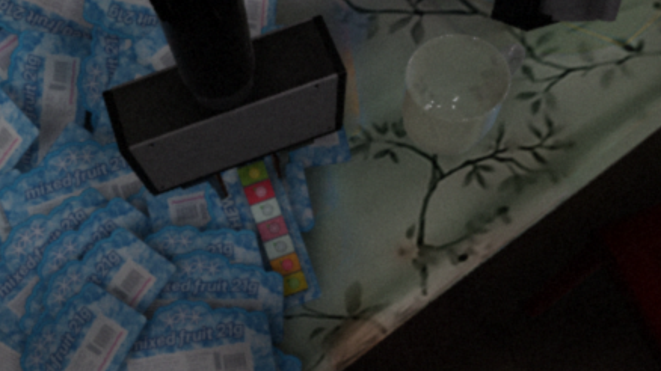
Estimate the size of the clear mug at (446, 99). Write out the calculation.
Physical size ≈ 10.6 cm
Edge pixels: (424, 149), (476, 37)
Apparent size = √((476 − 424)² + (149 − 37)²) = 123 px
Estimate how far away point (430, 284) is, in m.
0.598
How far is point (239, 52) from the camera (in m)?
0.342
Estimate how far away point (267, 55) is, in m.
0.403
